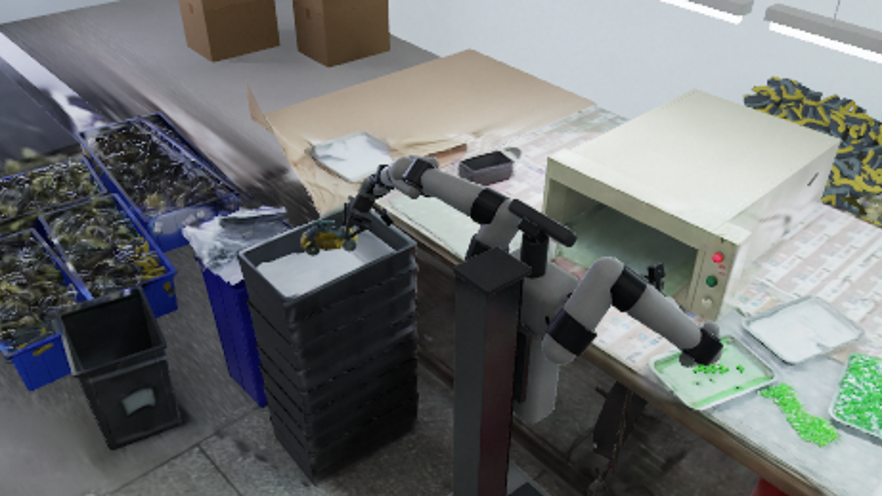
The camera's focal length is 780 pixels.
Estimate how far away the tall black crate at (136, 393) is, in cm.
283.2
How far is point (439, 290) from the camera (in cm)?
352.8
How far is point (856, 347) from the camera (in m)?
2.183
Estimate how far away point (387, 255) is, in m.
2.321
